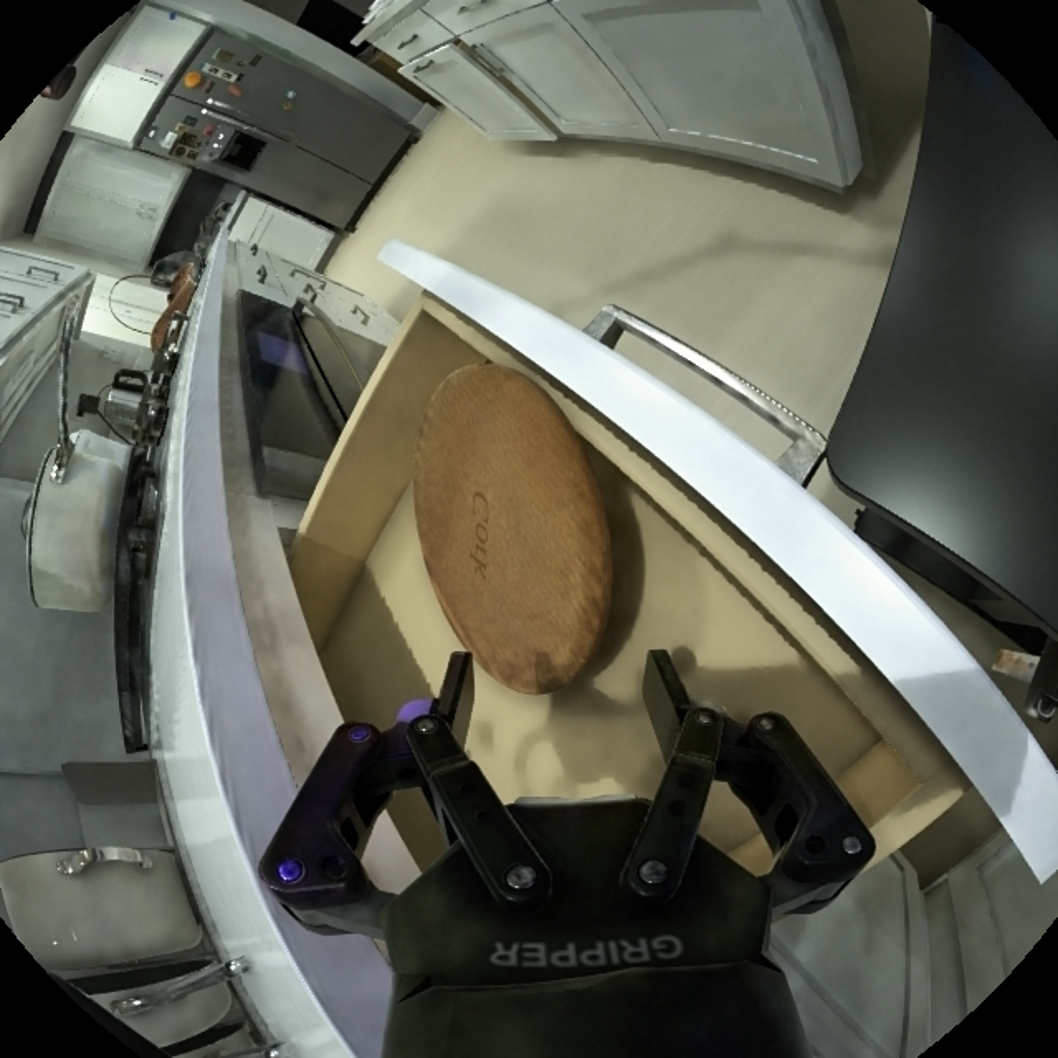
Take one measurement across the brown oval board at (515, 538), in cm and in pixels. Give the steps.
Physical span: about 17.1 cm
Endpoints: (472, 365), (553, 690)
Span in pixels = sqrt((553 - 472)^2 + (690 - 365)^2) = 335 px
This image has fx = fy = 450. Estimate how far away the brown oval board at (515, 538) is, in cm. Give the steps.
Distance = focal length * physical span / span in pixels = 450 * 17.1 / 335 = 23.0 cm
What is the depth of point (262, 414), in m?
0.427
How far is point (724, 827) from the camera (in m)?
0.181
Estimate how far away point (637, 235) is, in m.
1.141
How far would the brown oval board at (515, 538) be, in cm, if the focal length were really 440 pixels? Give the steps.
Distance = focal length * physical span / span in pixels = 440 * 17.1 / 335 = 22.5 cm
